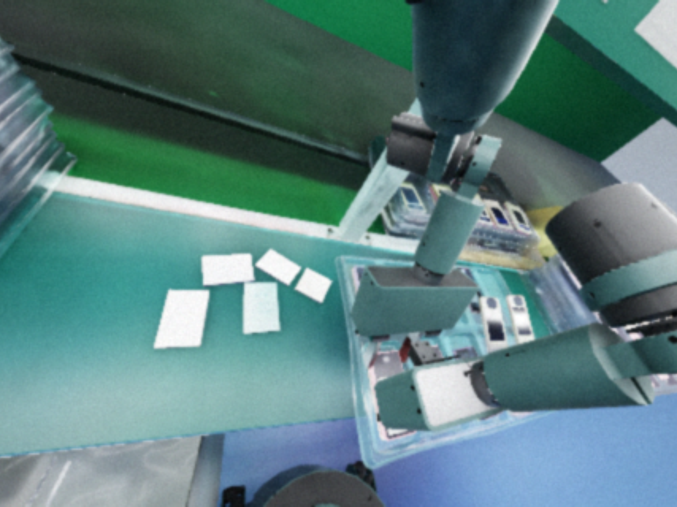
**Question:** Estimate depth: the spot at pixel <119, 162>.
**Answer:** 0.456 m

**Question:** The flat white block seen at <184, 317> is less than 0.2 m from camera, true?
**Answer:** no

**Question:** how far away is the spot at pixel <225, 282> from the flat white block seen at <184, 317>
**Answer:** 0.067 m

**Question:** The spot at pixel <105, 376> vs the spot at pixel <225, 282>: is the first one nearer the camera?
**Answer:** yes

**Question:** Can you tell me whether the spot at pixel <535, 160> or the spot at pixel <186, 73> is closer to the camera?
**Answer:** the spot at pixel <186, 73>

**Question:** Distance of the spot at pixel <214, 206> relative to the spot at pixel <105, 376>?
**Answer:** 0.272 m

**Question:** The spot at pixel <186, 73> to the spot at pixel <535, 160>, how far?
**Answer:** 1.651 m

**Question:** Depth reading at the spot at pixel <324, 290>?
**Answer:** 0.424 m

